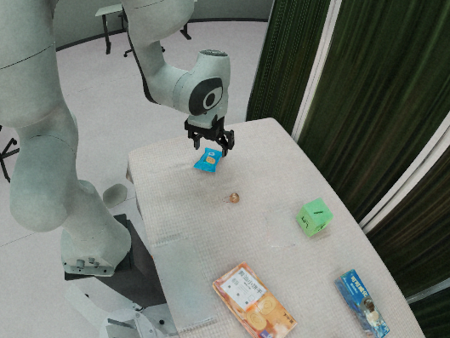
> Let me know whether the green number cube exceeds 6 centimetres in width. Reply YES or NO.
YES.
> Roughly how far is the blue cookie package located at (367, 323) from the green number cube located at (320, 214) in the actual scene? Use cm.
~32.7 centimetres
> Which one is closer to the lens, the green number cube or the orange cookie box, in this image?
Looks like the orange cookie box.
